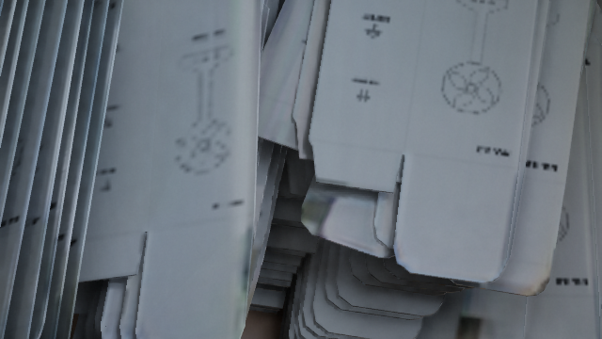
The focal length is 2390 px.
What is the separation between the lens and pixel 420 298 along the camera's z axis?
131.0 cm

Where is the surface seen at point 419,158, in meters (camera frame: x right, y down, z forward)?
(0.064, -0.006, 1.302)

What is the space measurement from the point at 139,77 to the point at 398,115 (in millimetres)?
144

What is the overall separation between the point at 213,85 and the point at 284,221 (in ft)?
0.305

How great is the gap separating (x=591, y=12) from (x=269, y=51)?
187 millimetres

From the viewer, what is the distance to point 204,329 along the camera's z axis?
3.978 ft

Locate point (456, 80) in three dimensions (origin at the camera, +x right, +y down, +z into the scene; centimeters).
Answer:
(8.6, -4.9, 132.7)

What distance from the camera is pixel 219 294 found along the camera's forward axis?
1.220m

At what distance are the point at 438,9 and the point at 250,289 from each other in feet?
0.631

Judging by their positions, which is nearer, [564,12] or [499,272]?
[499,272]

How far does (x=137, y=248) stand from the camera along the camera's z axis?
4.111ft

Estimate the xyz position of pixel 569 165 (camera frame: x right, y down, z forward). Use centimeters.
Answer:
(15.4, -0.2, 137.6)

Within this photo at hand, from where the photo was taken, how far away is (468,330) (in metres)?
1.321

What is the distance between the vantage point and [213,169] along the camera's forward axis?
126.2 centimetres

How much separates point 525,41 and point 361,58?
0.305ft

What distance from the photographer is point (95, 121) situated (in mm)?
1278

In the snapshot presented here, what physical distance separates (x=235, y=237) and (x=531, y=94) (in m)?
0.202

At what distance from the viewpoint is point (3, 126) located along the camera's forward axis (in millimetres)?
1281

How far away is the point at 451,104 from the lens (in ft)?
4.328

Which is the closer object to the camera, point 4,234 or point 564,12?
point 4,234
